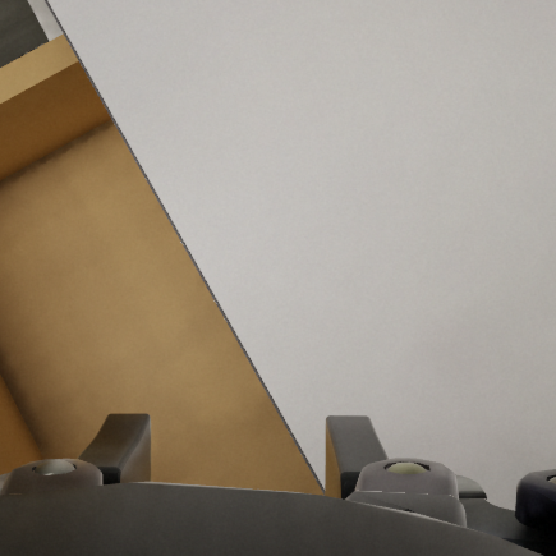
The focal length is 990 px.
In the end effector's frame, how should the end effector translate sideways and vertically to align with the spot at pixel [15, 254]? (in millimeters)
107 mm left, then 20 mm up.
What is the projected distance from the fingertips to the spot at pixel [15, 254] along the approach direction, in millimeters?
282 mm.
